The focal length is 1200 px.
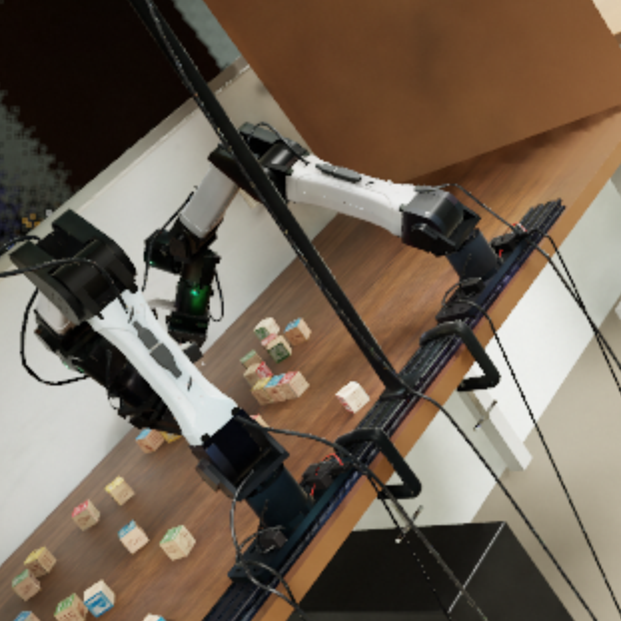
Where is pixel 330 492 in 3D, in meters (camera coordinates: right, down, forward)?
(0.024, 0.219, 1.447)

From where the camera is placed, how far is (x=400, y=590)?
6.060 ft

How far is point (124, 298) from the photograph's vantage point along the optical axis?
4.535 feet

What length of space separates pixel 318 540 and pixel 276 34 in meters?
1.315

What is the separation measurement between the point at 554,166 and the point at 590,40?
0.743ft

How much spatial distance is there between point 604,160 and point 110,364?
2.787 ft

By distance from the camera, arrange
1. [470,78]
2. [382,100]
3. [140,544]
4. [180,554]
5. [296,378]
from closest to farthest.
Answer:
[180,554] < [140,544] < [296,378] < [470,78] < [382,100]

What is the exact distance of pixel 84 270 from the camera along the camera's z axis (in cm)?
136.8

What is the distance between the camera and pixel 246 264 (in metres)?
2.445

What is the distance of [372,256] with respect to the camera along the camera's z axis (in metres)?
2.218

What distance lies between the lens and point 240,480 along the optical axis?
4.694ft

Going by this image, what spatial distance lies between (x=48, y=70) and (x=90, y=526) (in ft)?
2.895

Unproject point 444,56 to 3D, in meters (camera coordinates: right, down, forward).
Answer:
(0.249, -0.473, 2.241)

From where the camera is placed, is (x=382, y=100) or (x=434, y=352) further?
(x=382, y=100)

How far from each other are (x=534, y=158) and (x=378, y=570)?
0.773 meters

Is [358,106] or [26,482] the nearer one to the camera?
[26,482]

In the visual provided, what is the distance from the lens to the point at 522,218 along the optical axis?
73.11 inches

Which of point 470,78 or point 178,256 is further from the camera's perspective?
point 470,78

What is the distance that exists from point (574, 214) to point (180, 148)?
879 mm

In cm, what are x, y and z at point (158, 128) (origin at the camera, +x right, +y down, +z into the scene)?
(-30.1, -36.1, 239.9)

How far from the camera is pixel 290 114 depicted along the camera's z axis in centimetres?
256.9

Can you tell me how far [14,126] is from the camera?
220.9 centimetres

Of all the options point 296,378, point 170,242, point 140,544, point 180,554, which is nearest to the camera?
point 180,554
